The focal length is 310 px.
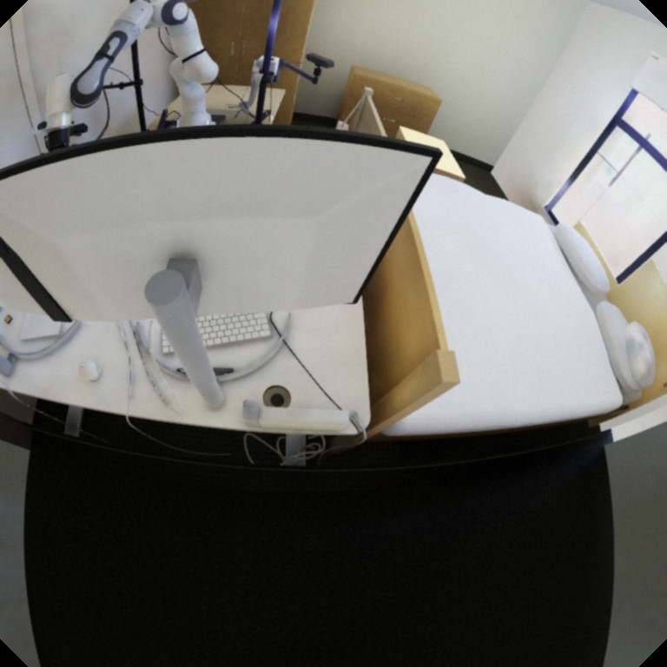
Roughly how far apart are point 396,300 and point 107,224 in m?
0.709

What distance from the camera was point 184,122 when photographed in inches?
40.64

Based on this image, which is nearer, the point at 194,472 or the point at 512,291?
the point at 194,472

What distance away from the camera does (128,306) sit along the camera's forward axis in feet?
1.403

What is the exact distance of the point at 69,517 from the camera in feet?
2.999

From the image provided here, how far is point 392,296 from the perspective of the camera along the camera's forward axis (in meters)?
0.872

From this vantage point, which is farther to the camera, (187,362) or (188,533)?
(188,533)

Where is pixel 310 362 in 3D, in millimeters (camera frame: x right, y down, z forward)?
(-56, 71, 759)

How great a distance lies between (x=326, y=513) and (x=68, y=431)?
1.319 metres

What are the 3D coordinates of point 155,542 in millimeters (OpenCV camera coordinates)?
(-789, 924, 1002)

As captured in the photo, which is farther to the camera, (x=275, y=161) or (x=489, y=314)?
(x=489, y=314)

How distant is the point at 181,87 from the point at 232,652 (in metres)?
2.442

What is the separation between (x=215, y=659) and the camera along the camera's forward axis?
0.767 m

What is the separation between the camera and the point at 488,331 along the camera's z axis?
3.804ft

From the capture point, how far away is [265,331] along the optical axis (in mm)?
759

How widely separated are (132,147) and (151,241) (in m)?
0.122

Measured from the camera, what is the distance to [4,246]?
0.847 feet

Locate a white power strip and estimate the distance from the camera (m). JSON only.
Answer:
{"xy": [289, 416], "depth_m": 0.610}

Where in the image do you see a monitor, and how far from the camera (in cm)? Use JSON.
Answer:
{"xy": [63, 214], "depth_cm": 24.7}
